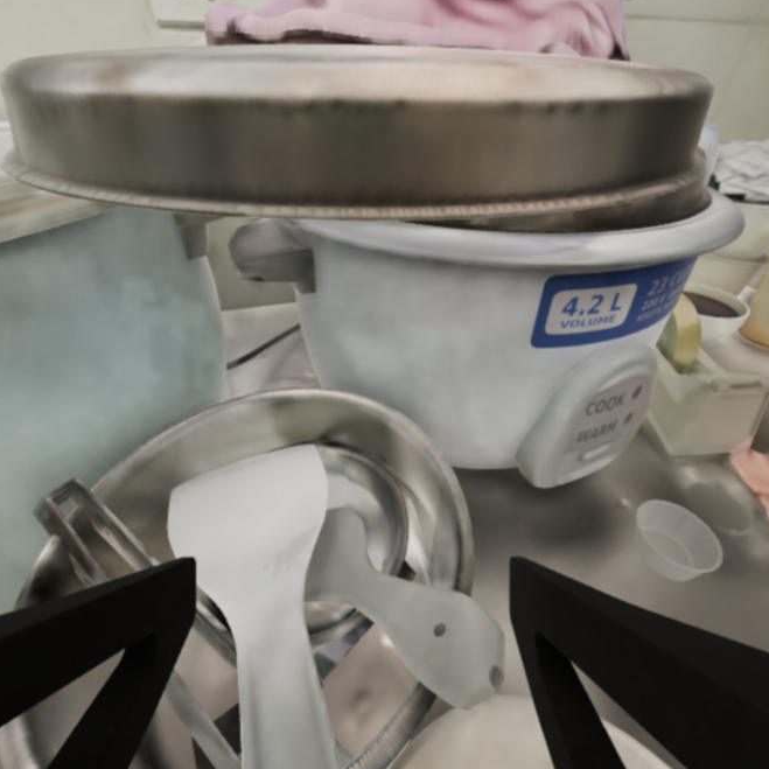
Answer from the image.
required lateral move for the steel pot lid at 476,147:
right
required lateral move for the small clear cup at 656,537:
right
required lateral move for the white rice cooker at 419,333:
right
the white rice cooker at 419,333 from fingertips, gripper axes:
right 2.8 cm, up 5.4 cm and forward 14.8 cm
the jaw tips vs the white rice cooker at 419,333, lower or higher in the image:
lower
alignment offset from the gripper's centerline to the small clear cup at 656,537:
right 21.6 cm and down 10.5 cm
